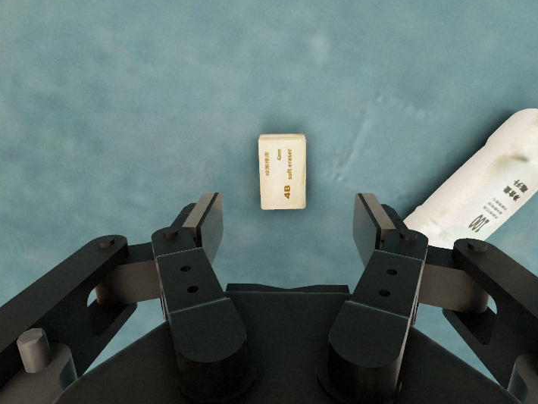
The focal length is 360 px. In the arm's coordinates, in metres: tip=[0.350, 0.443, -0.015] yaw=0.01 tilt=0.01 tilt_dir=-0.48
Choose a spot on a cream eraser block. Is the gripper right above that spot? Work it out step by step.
Cream eraser block: pixel (286, 165)
Going straight down, the gripper lands at: (286, 175)
Offset right in the picture ~ 0.000 m
Offset up in the picture ~ 0.006 m
Picture right, in the arm's axes = (cos(yaw), sin(yaw)) = (cos(0.01), sin(0.01)) = (1.000, 0.010)
Picture up, in the arm's axes = (-sin(yaw), cos(yaw)) = (-0.010, 1.000)
Move = offset right * picture right + offset up * picture up = 0.000 * (1.000, 0.010) + 0.006 * (-0.010, 1.000) = (0.000, 0.006) m
Goal = tip + move = (0.350, 0.443) + (0.000, 0.006) = (0.350, 0.449) m
Distance to move = sqrt(0.000**2 + 0.006**2) = 0.006 m
Lined up (within 0.02 m)? 0.006 < 0.02, so yes
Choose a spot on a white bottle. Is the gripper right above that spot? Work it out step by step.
White bottle: pixel (498, 183)
Going straight down, the gripper lands at: (286, 175)
Offset right in the picture ~ 0.108 m
Offset up in the picture ~ 0.003 m
Picture right, in the arm's axes = (cos(yaw), sin(yaw)) = (cos(0.01), sin(0.01)) = (1.000, 0.010)
Picture up, in the arm's axes = (-sin(yaw), cos(yaw)) = (-0.010, 1.000)
Move = offset right * picture right + offset up * picture up = 0.108 * (1.000, 0.010) + 0.003 * (-0.010, 1.000) = (0.108, 0.004) m
Goal = tip + move = (0.350, 0.443) + (0.108, 0.004) = (0.458, 0.447) m
Distance to move = sqrt(0.108**2 + 0.004**2) = 0.108 m
Lined up (within 0.02 m)? 0.108 >= 0.02, so no
